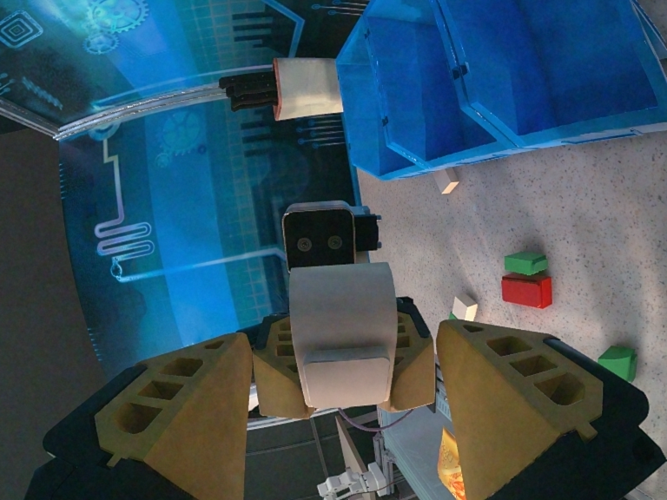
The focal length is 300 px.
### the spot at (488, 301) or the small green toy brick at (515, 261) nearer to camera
The small green toy brick at (515, 261)

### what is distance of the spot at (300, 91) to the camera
~551mm

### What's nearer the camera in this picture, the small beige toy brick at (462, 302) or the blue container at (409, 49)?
The blue container

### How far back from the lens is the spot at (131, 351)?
~759mm

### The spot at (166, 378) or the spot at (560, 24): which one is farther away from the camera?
The spot at (560, 24)

